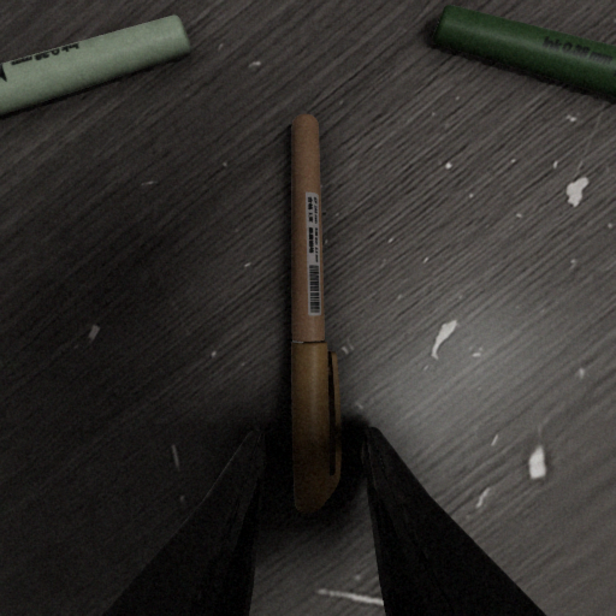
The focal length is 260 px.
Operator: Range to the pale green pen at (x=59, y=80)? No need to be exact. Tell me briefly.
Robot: The camera is 9 centimeters from the pale green pen at (x=59, y=80).
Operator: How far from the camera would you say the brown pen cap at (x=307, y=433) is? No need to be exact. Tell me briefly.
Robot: The camera is 9 centimeters from the brown pen cap at (x=307, y=433).
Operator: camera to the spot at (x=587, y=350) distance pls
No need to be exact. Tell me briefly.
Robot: Depth: 10 centimeters.
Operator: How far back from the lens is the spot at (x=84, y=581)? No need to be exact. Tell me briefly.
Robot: 10 centimeters from the camera.
